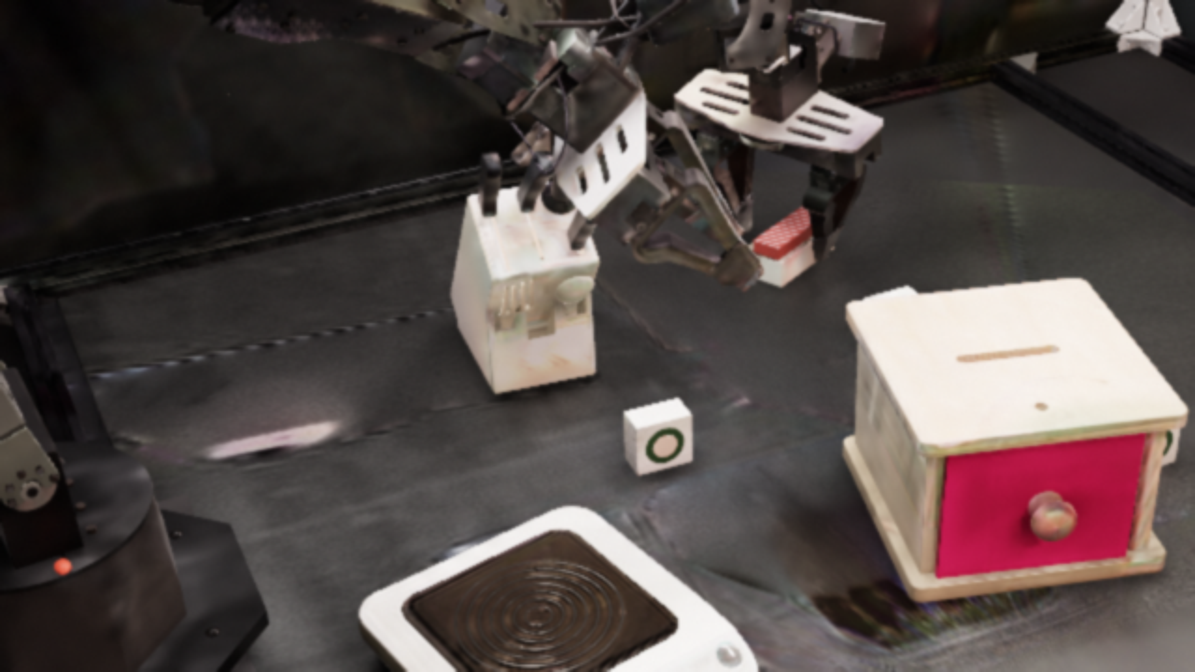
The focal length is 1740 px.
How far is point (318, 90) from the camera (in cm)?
131.6
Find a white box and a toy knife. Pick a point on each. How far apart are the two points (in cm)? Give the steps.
White box: pixel (671, 432), depth ≈ 106.2 cm
Toy knife: pixel (488, 202), depth ≈ 108.6 cm
Offset in the image plane ≈ 18.2 cm
Depth offset = 108.6 - 106.2 = 2.4 cm
Distance = sqrt(offset in the image plane^2 + depth offset^2) = sqrt(18.2^2 + 2.4^2) = 18.4 cm
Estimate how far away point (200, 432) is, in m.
1.13
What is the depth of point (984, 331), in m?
1.00
